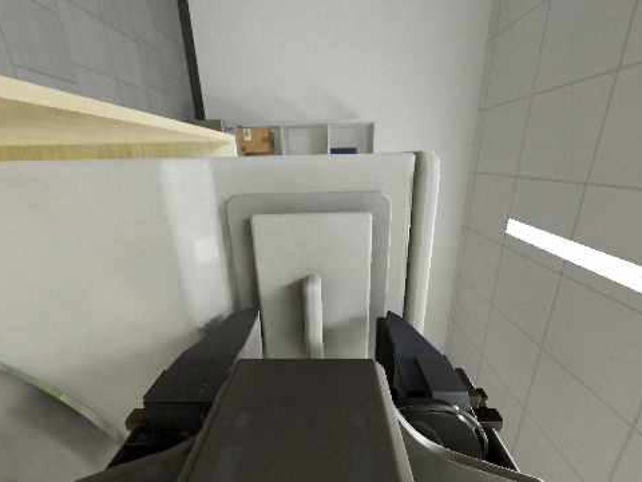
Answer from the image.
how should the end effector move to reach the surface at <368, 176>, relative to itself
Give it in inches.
right by 0.8 inches, then up by 2.5 inches, then forward by 0.4 inches

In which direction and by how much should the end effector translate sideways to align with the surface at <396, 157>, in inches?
right by 1.3 inches

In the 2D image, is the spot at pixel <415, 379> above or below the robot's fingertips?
below

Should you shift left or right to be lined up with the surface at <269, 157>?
left

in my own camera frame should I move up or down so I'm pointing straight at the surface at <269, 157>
up

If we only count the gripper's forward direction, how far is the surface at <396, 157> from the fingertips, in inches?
~0.4 inches

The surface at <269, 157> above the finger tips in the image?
yes

